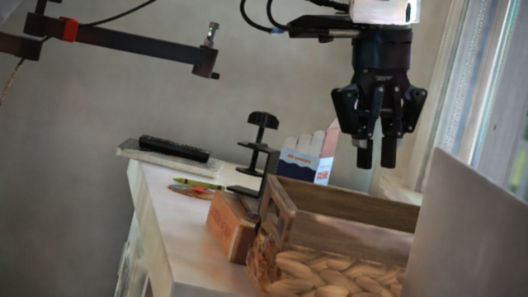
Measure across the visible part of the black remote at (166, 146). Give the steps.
True span ~ 12.8 cm
Edge pixels: (139, 140), (209, 157)
Span in pixels = sqrt((209 - 139)**2 + (157 - 140)**2) = 72 px
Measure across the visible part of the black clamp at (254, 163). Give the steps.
True span ~ 12.1 cm
Edge pixels: (246, 196), (267, 113)
Span in pixels = sqrt((267 - 246)**2 + (196 - 113)**2) = 86 px
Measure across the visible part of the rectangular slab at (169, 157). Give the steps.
True span ~ 18.4 cm
Edge pixels: (118, 145), (220, 170)
Span in pixels = sqrt((220 - 118)**2 + (170 - 145)**2) = 105 px
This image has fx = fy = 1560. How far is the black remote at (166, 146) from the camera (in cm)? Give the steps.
Depth = focal length * true span / span in pixels = 1560 * 12.8 / 72 = 277.3 cm
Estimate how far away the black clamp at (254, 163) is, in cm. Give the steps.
Depth = focal length * true span / span in pixels = 1560 * 12.1 / 86 = 219.5 cm
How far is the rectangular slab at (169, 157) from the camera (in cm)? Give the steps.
Depth = focal length * true span / span in pixels = 1560 * 18.4 / 105 = 273.4 cm
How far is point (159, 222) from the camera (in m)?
2.176
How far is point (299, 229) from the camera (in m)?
1.799
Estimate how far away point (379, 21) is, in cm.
184.2
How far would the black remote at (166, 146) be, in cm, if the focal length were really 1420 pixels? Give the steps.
Depth = focal length * true span / span in pixels = 1420 * 12.8 / 72 = 252.4 cm
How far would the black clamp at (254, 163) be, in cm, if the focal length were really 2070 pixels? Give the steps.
Depth = focal length * true span / span in pixels = 2070 * 12.1 / 86 = 291.2 cm
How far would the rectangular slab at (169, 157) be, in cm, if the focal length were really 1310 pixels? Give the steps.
Depth = focal length * true span / span in pixels = 1310 * 18.4 / 105 = 229.6 cm
